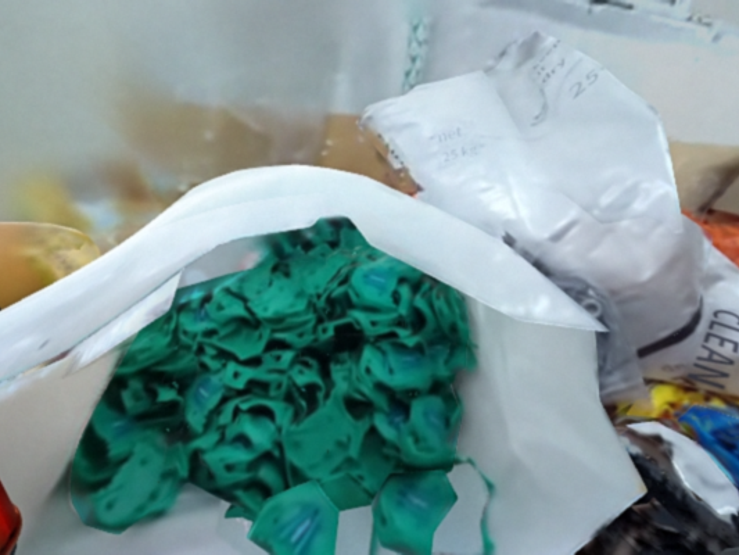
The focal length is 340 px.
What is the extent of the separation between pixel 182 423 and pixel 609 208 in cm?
52.9

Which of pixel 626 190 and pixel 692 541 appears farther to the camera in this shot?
pixel 626 190

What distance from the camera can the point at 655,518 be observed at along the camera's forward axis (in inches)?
11.66

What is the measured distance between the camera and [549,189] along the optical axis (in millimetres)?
432

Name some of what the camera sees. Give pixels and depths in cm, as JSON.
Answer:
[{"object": "white sack", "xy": [558, 96], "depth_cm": 55.1}]

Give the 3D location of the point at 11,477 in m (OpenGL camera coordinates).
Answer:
(-0.241, -0.134, -0.215)

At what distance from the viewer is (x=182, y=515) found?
0.887ft

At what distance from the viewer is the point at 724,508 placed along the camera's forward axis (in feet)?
1.035

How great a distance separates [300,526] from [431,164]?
423 millimetres

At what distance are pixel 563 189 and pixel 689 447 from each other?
30.6cm

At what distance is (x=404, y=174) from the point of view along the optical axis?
0.457m

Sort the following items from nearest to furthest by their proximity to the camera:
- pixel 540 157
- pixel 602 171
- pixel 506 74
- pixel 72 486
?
pixel 72 486
pixel 602 171
pixel 540 157
pixel 506 74

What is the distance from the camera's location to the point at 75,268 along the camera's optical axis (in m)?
0.442

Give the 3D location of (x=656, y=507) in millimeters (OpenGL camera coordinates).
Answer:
(248, -200, -305)

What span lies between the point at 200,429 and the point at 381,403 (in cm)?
17.4

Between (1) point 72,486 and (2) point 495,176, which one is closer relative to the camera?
(1) point 72,486

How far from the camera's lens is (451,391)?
0.372 metres

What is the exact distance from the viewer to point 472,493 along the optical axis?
0.967ft
